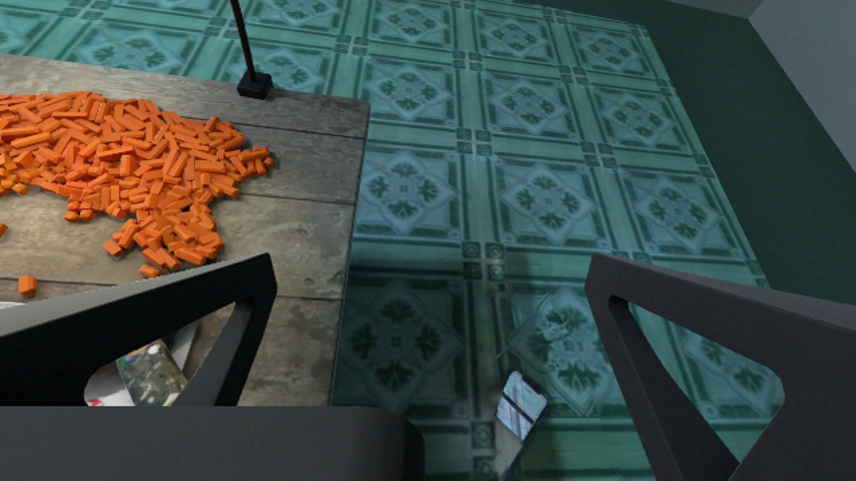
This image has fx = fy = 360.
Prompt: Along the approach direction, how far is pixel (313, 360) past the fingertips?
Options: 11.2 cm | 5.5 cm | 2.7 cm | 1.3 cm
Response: 11.2 cm

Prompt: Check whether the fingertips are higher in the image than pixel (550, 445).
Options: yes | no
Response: yes

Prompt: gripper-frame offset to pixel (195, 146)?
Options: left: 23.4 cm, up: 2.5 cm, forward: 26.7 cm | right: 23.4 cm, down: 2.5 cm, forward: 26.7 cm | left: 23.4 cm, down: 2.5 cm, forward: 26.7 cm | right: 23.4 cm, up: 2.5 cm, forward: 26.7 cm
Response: left: 23.4 cm, down: 2.5 cm, forward: 26.7 cm

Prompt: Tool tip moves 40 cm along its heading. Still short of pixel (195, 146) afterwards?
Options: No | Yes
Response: No

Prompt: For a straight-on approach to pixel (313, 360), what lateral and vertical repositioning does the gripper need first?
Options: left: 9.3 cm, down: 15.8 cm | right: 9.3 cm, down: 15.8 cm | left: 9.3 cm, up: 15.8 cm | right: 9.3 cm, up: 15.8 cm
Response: left: 9.3 cm, down: 15.8 cm

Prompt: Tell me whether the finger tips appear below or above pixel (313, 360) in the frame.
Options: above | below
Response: above

